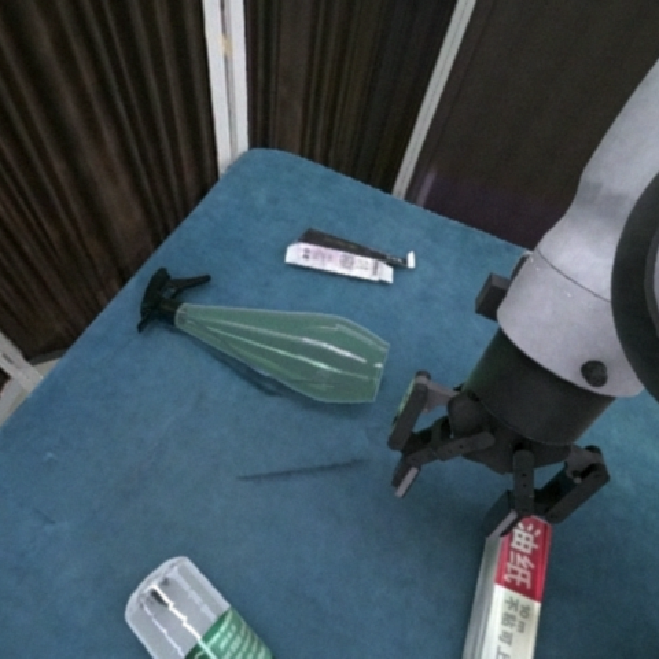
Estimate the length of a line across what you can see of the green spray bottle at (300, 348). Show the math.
Real size ≈ 23.4 cm
Endpoints: (178, 308), (381, 375)
Size in the image = sqrt((381 - 178)^2 + (375 - 308)^2) = 214 px
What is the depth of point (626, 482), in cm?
49.7
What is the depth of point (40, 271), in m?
0.766
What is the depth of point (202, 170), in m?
0.727
